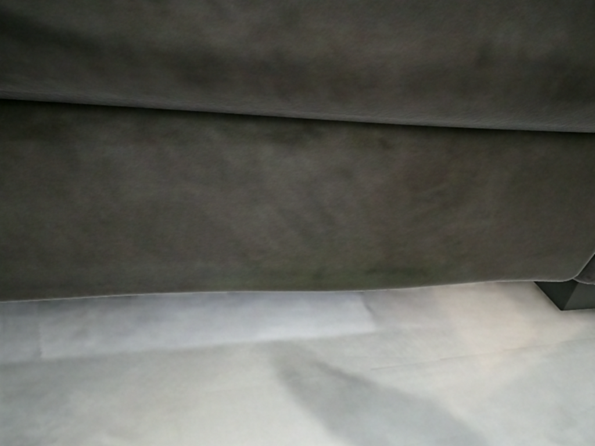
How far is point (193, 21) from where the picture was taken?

Roughly 17.1 centimetres

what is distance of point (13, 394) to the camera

Roughly 29.7 centimetres

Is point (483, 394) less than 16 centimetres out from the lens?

No

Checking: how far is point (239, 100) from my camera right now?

Roughly 21.3 centimetres

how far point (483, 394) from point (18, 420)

Roughly 34.1 centimetres

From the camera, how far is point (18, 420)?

Roughly 28.3 centimetres

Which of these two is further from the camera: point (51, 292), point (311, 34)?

Point (51, 292)

